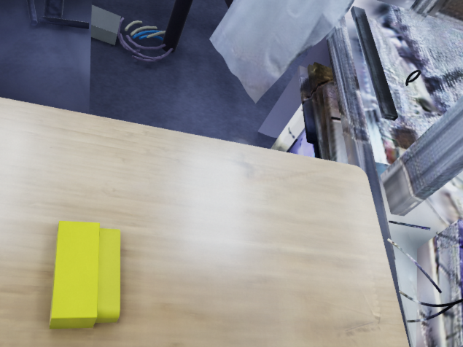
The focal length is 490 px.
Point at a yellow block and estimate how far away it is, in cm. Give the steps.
Position in the image: (87, 262)
Edge pixels: (84, 327), (89, 222)
Span in pixels = √((89 - 84)² + (327 - 222)²) = 105 px
Real span ≈ 9.9 cm
Distance from the camera = focal length · real span / span in pixels = 490 · 9.9 / 105 = 46.2 cm
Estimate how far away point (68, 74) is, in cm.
70.8
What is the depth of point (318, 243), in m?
0.61
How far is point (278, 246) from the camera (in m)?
0.59
